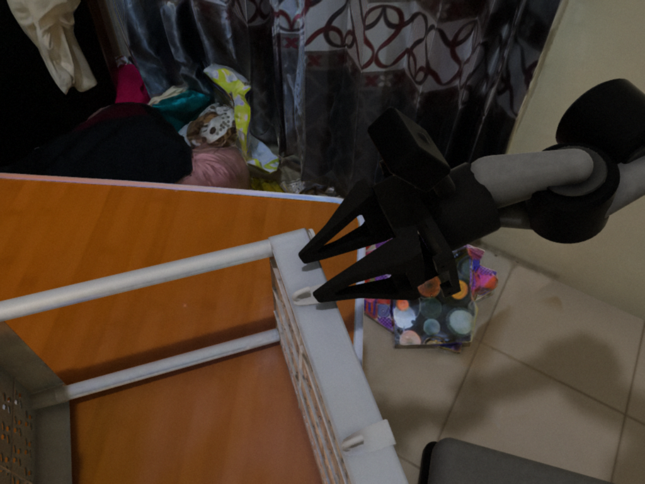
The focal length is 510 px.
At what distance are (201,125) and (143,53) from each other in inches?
12.07

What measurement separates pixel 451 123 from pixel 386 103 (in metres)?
0.221

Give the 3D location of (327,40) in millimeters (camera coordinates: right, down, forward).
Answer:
(13, -506, 1281)

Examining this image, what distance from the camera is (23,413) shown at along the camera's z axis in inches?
19.72

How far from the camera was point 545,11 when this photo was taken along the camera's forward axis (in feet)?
3.300

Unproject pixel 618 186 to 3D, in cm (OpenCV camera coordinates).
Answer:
(20.0, -3.8, 34.4)

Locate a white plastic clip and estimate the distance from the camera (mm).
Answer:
(351, 445), 336 mm

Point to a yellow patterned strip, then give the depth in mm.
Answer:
(234, 79), 1591 mm

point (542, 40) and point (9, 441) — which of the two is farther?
point (542, 40)

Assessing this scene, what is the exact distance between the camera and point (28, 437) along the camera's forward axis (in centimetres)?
49.8

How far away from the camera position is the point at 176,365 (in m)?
0.554

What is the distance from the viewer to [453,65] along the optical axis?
119.9 cm

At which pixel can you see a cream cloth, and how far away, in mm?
(50,31), 1373 mm

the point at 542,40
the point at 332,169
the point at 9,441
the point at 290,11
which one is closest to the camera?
the point at 9,441

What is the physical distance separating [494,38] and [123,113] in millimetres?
1076

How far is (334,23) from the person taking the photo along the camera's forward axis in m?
1.254

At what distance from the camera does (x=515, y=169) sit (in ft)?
1.146

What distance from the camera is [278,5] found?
1.307m

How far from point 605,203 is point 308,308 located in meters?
0.223

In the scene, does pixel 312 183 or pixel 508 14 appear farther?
pixel 312 183
